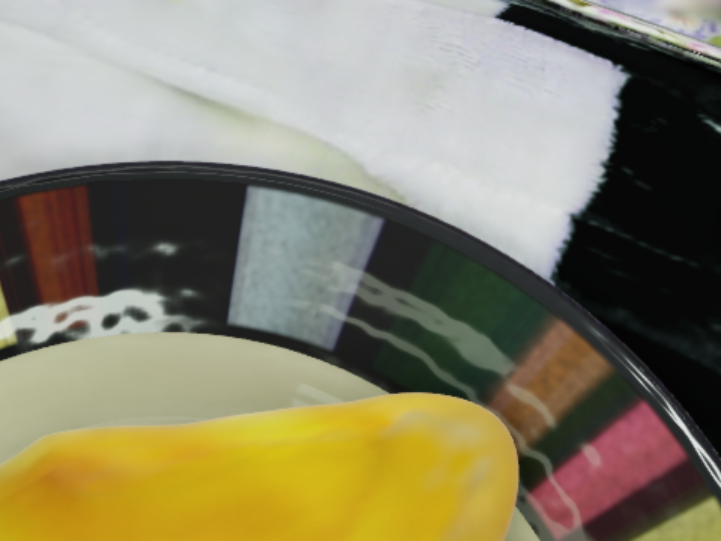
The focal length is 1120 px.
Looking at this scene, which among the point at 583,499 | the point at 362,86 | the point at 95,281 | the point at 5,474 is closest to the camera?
the point at 5,474

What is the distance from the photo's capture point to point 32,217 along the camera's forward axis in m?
0.219

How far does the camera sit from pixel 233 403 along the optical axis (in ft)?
0.707

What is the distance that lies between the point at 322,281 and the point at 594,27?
3.84 inches

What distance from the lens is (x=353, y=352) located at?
0.215m

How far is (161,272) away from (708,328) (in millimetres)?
108

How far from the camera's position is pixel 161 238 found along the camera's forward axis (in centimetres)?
22.0

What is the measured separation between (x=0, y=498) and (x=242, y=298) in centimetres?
6.9

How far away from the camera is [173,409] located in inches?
8.48

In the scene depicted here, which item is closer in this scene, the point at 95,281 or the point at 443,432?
the point at 443,432

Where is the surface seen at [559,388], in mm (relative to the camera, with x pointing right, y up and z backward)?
(36, -22, -204)

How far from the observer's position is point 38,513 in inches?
6.18

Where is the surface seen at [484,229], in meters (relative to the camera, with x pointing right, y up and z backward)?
(0.025, 0.008, -0.228)

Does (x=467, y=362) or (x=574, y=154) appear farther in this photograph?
(x=574, y=154)

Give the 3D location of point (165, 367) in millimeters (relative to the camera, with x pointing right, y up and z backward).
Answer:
(-38, -19, -217)

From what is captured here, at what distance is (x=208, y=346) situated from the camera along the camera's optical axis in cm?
21.8

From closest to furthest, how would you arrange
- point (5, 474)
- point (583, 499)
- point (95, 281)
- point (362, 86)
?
point (5, 474)
point (583, 499)
point (95, 281)
point (362, 86)

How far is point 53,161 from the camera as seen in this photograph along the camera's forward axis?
0.802 feet

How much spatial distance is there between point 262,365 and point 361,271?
0.027 m

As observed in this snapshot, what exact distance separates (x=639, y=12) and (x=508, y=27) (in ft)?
0.146

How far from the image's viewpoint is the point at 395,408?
0.185 metres

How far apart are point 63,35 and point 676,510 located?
17.0 centimetres
